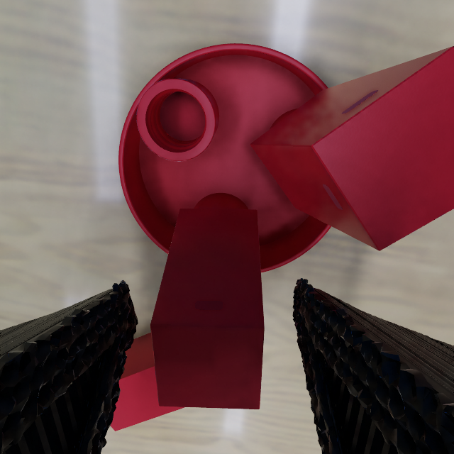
Query: Point 336,49: how far above or below the gripper axis, as the wrist camera sees it?
Result: 8.1 centimetres up
Query: Tell me the distance between the camera and point 440,325.
Result: 20.9 centimetres
Query: What planar move lines the claw up with point 211,432, no forward motion?
Result: 0.8 centimetres to the left, 17.6 centimetres down
Query: Work out how far left or right point 336,49 is from the claw.
Result: 5.3 centimetres to the right
Query: If the end effector travels 4 centimetres straight along where it's pointed, does it stop short of point 336,49?
Result: yes
